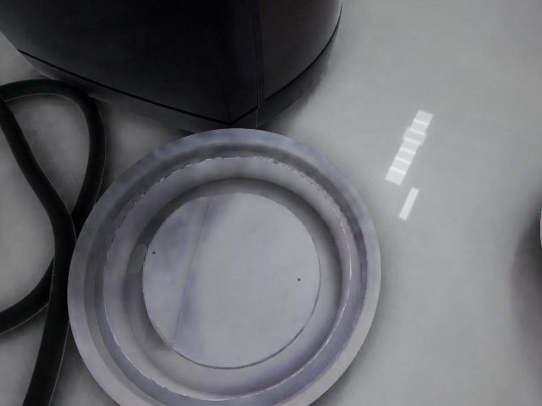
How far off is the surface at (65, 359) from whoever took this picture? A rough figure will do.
approx. 12 centimetres
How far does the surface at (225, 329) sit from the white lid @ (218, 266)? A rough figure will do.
approx. 2 centimetres
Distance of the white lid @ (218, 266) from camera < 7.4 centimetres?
no
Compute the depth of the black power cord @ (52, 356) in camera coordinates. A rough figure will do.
approx. 11 centimetres
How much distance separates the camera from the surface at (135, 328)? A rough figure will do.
approx. 12 centimetres
